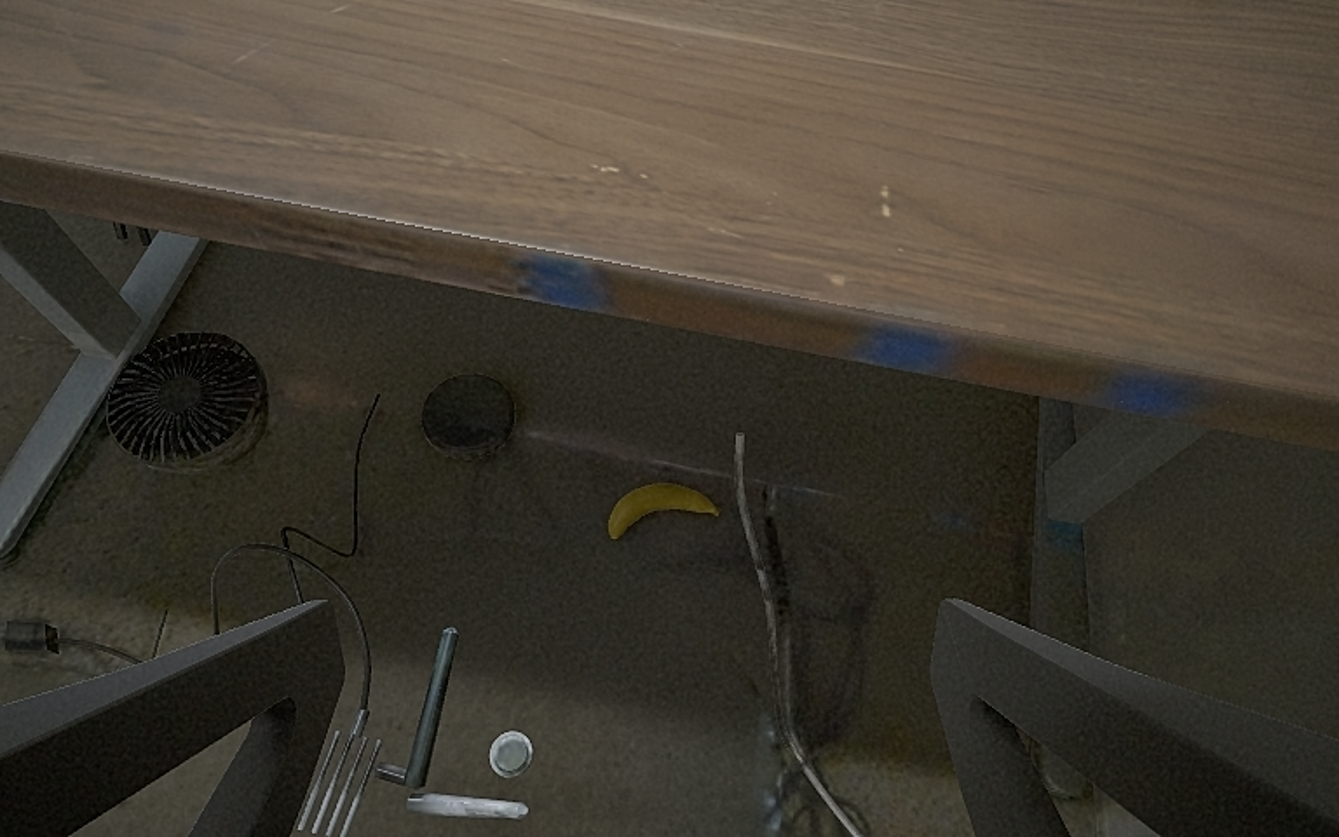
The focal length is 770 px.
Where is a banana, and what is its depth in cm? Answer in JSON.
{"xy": [640, 503], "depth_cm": 108.7}
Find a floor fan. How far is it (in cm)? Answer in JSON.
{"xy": [213, 410], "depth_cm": 106.1}
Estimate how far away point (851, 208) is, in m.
0.232
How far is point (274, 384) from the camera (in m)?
1.185
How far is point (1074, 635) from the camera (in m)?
1.029
